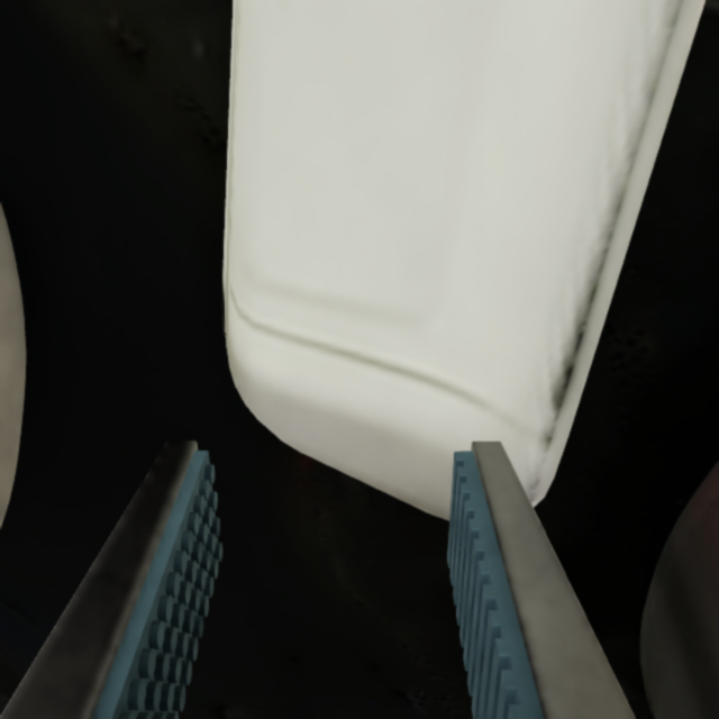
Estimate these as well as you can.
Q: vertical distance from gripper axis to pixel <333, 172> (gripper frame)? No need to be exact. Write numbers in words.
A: up: five centimetres
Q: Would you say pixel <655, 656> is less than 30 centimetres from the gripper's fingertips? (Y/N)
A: Y
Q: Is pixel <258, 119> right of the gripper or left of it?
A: left
